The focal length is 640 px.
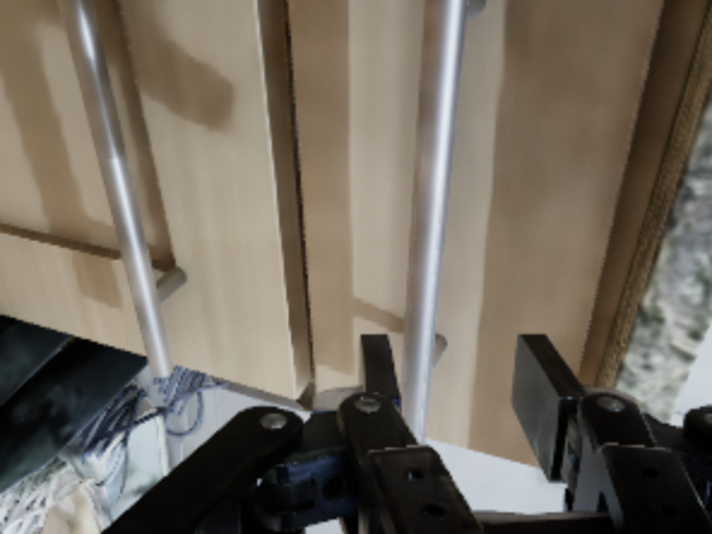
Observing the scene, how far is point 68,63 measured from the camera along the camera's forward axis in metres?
0.272

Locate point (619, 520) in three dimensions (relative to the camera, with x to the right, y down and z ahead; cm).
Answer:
(3.8, 3.6, 8.9)

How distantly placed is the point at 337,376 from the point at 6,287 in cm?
20.0

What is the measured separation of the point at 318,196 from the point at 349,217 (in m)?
0.014

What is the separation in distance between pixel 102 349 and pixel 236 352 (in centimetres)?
16.6

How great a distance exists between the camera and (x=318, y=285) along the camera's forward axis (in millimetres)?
265

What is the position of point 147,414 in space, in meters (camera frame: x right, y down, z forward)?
(-0.169, 0.122, 0.511)

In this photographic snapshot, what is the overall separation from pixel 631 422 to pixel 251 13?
6.95 inches

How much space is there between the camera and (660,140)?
207mm

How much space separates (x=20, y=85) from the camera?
0.943 feet

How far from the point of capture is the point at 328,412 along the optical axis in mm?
132

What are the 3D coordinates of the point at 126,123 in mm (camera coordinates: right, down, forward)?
(-97, -59, 275)

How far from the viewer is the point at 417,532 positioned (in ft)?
0.268

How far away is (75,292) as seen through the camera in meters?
0.333

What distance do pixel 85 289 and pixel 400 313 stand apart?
0.173 meters

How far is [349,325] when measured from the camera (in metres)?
0.269

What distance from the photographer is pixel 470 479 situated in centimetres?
117.2
